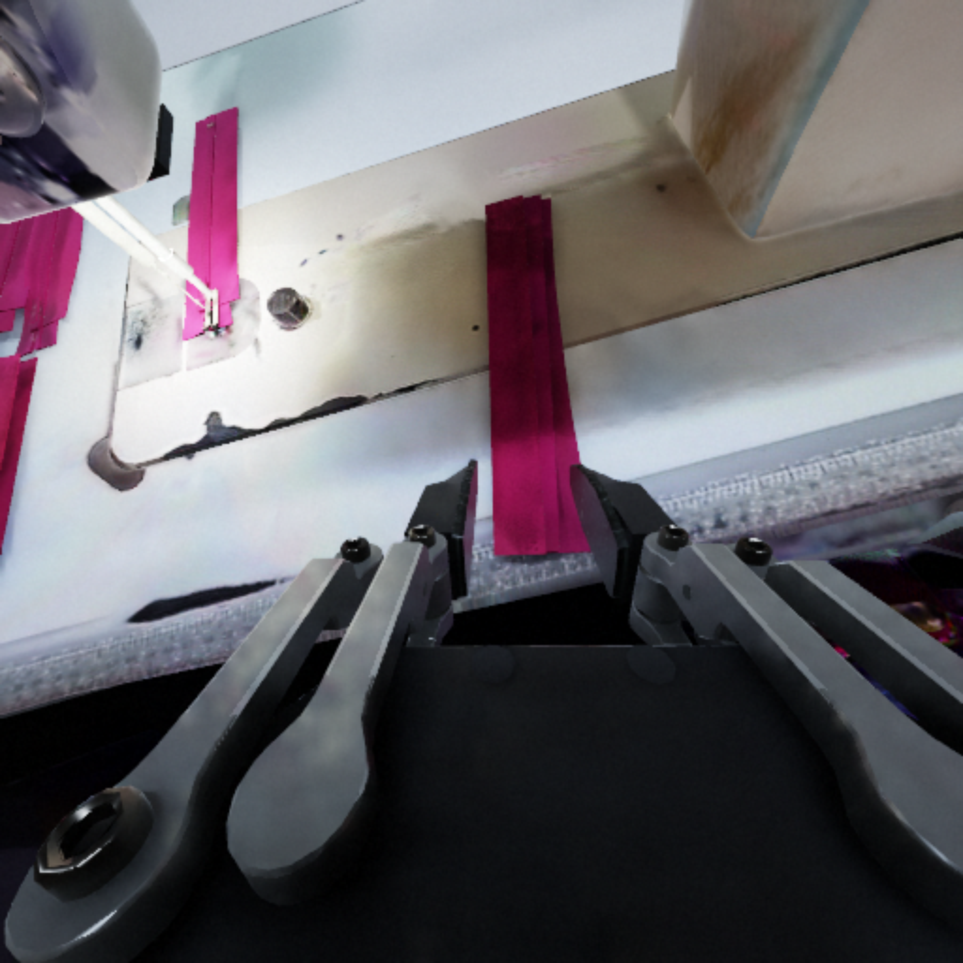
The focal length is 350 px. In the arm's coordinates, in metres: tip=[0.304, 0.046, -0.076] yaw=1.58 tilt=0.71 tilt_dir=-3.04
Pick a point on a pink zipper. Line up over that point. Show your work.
Pink zipper: at (25, 380)
Spot straight below the gripper: (523, 485)
Offset right in the picture ≈ -0.319 m
Offset up in the picture ≈ 0.082 m
Picture right, in the arm's axes = (cos(yaw), sin(yaw)) = (cos(1.58), sin(1.58)) = (-0.009, 1.000)
Picture up, in the arm's axes = (-sin(yaw), cos(yaw)) = (-1.000, -0.009)
Move = offset right · picture right + offset up · picture up = -0.319 · (-0.009, 1.000) + 0.082 · (-1.000, -0.009) = (-0.079, -0.320) m
Target = tip + move = (0.304, 0.046) + (-0.079, -0.320) = (0.225, -0.274) m
Distance to move = √((-0.079)² + (-0.320)²) = 0.330 m
Lined up to begin with (within 0.02 m)? 0.330 ≥ 0.02, so no
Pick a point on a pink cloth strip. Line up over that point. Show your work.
Pink cloth strip: at (518, 442)
Spot straight below the gripper: (523, 485)
Offset right in the picture ≈ -0.002 m
Offset up in the picture ≈ 0.021 m
Picture right, in the arm's axes = (cos(yaw), sin(yaw)) = (cos(1.58), sin(1.58)) = (-0.009, 1.000)
Picture up, in the arm's axes = (-sin(yaw), cos(yaw)) = (-1.000, -0.009)
Move = offset right · picture right + offset up · picture up = -0.002 · (-0.009, 1.000) + 0.021 · (-1.000, -0.009) = (-0.021, -0.002) m
Target = tip + move = (0.304, 0.046) + (-0.021, -0.002) = (0.283, 0.044) m
Distance to move = √((-0.021)² + (-0.002)²) = 0.021 m
Lined up to begin with (within 0.02 m)? 0.021 ≥ 0.02, so no
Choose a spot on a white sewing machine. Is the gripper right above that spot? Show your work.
White sewing machine: at (852, 121)
Spot straight below the gripper: (523, 485)
Offset right in the picture ≈ 0.132 m
Offset up in the picture ≈ 0.131 m
Picture right, in the arm's axes = (cos(yaw), sin(yaw)) = (cos(1.58), sin(1.58)) = (-0.009, 1.000)
Picture up, in the arm's axes = (-sin(yaw), cos(yaw)) = (-1.000, -0.009)
Move = offset right · picture right + offset up · picture up = 0.132 · (-0.009, 1.000) + 0.131 · (-1.000, -0.009) = (-0.132, 0.131) m
Target = tip + move = (0.304, 0.046) + (-0.132, 0.131) = (0.172, 0.177) m
Distance to move = √((-0.132)² + 0.131²) = 0.186 m
Lined up (within 0.02 m)? 0.186 ≥ 0.02, so no
